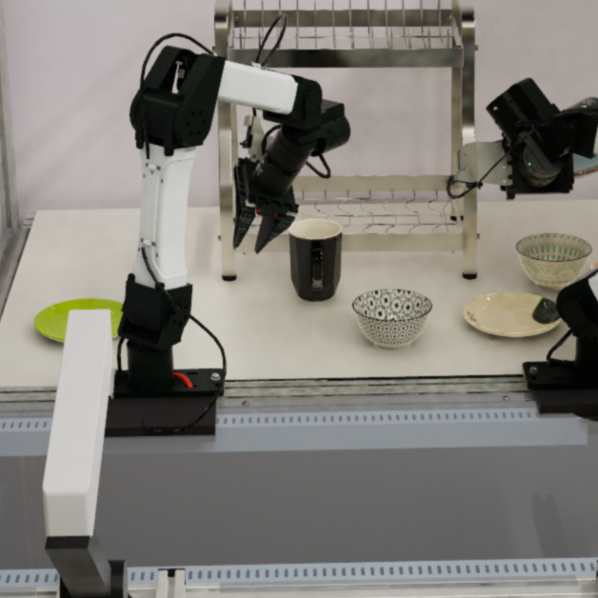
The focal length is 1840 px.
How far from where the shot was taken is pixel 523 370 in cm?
255.4

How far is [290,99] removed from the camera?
256.9 cm

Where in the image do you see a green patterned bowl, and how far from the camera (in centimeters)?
(543,266), 283.2 centimeters

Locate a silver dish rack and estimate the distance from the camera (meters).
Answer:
[463,10], 2.838 meters

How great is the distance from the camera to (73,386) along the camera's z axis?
1.67 meters

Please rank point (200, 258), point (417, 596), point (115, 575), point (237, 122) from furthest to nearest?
1. point (237, 122)
2. point (200, 258)
3. point (417, 596)
4. point (115, 575)

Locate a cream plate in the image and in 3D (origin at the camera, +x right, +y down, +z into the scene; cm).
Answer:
(502, 319), at (30.5, 3.1, 276.6)

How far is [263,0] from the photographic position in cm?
314.0

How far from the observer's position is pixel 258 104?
253.2cm

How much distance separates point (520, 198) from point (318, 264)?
65.3 cm

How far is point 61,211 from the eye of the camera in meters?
3.23

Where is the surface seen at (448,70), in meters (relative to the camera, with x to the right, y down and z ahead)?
(0.260, -0.395, 3.194)

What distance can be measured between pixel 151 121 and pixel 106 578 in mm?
865

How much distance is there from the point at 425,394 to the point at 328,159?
2.671 ft

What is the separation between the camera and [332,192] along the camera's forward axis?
3278mm

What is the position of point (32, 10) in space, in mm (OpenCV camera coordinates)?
(-453, -491, 3140)

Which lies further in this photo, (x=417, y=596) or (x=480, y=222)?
(x=480, y=222)

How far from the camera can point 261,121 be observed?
322.4 centimetres

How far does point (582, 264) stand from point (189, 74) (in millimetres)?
764

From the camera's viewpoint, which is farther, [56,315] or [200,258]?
[200,258]
